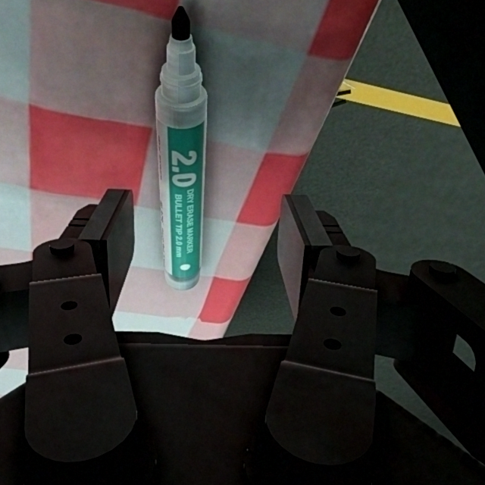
depth reading for the green marker located at (186, 138) (metres):
0.164
required jaw opening for the green marker located at (186, 138) (metres):
0.016
